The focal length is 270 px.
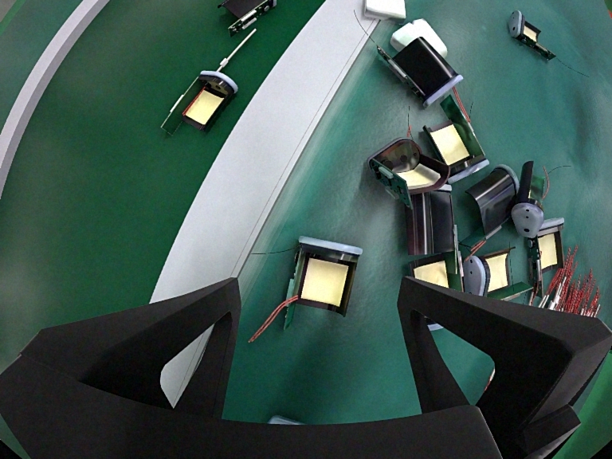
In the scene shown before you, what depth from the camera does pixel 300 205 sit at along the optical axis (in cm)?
16.5

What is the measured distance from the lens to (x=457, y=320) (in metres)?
0.06

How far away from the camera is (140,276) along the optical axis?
181 mm

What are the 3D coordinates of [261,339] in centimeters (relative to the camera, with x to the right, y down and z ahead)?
(-2.8, 6.9, 16.1)

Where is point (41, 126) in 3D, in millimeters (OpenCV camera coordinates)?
(-308, -120, 195)

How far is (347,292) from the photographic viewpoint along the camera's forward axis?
153mm

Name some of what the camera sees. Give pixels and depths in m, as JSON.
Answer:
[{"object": "grey rail", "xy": [199, 249], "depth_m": 0.165}, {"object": "electronic component", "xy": [493, 276], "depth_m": 0.156}]

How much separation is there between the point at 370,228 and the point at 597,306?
26.1 cm

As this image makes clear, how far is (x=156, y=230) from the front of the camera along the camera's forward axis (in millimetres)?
182

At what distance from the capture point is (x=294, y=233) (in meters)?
0.16

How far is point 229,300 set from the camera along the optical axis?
0.09m

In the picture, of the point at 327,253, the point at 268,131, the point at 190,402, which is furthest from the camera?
the point at 268,131

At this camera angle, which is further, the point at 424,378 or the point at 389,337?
the point at 389,337

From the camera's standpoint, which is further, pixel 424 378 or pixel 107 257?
pixel 107 257

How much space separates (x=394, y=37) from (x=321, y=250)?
6.47 inches

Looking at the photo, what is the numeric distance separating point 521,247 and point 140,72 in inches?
13.85

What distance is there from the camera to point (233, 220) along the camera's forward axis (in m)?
0.17

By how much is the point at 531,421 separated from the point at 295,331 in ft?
0.46
